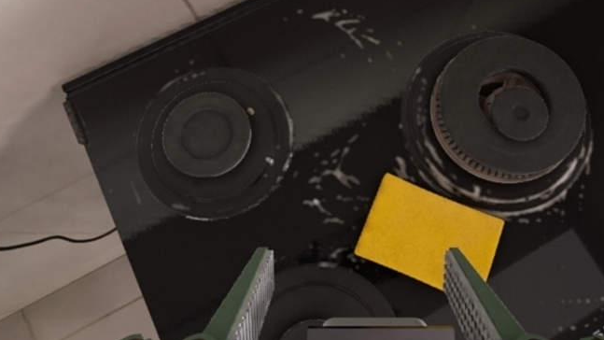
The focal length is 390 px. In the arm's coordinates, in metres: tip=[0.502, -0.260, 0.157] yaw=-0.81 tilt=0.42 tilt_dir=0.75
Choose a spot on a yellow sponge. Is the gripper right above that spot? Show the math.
Yellow sponge: at (420, 227)
Going straight down, the gripper lands at: (351, 247)
Offset right in the image ≈ 0.063 m
Offset up in the image ≈ 0.018 m
Image right, in the arm's axes = (cos(yaw), sin(yaw)) = (cos(-0.81), sin(-0.81)) = (0.689, -0.724)
Image up, in the arm's axes = (-sin(yaw), cos(yaw)) = (0.724, 0.689)
Move = offset right × image right + offset up × image up = 0.063 × (0.689, -0.724) + 0.018 × (0.724, 0.689) = (0.056, -0.033) m
Target = tip + move = (0.502, -0.260) + (0.056, -0.033) = (0.558, -0.293) m
Distance to move = √(0.056² + (-0.033)²) = 0.065 m
Lined up (within 0.02 m)? 0.065 ≥ 0.02, so no
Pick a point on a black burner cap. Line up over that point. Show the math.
Black burner cap: at (214, 120)
Going straight down, the gripper lands at: (351, 247)
Offset right in the image ≈ -0.132 m
Offset up in the image ≈ 0.118 m
Image right, in the arm's axes = (cos(yaw), sin(yaw)) = (cos(-0.81), sin(-0.81)) = (0.689, -0.724)
Image up, in the arm's axes = (-sin(yaw), cos(yaw)) = (0.724, 0.689)
Move = offset right × image right + offset up × image up = -0.132 × (0.689, -0.724) + 0.118 × (0.724, 0.689) = (-0.006, 0.177) m
Target = tip + move = (0.502, -0.260) + (-0.006, 0.177) = (0.496, -0.083) m
Distance to move = √((-0.006)² + 0.177²) = 0.177 m
Lined up before moving (within 0.02 m)? 0.177 ≥ 0.02, so no
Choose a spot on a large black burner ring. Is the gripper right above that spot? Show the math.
Large black burner ring: at (504, 155)
Going straight down, the gripper lands at: (351, 247)
Offset right in the image ≈ 0.142 m
Offset up in the image ≈ 0.082 m
Image right, in the arm's axes = (cos(yaw), sin(yaw)) = (cos(-0.81), sin(-0.81)) = (0.689, -0.724)
Image up, in the arm's axes = (-sin(yaw), cos(yaw)) = (0.724, 0.689)
Move = offset right × image right + offset up × image up = 0.142 × (0.689, -0.724) + 0.082 × (0.724, 0.689) = (0.157, -0.046) m
Target = tip + move = (0.502, -0.260) + (0.157, -0.046) = (0.659, -0.306) m
Distance to move = √(0.157² + (-0.046)²) = 0.164 m
Lined up (within 0.02 m)? 0.164 ≥ 0.02, so no
